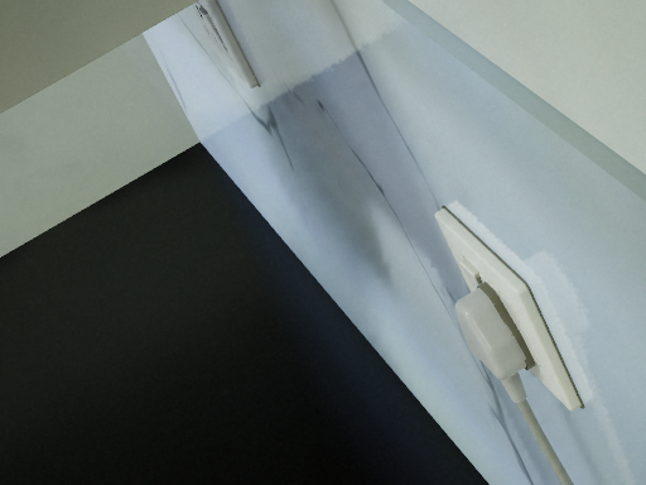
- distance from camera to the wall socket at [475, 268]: 1.18 m
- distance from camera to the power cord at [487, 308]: 1.16 m
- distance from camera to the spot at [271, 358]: 2.01 m
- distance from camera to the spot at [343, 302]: 1.98 m
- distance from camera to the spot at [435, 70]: 1.03 m
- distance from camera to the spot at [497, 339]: 1.15 m
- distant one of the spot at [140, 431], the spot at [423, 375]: the spot at [140, 431]
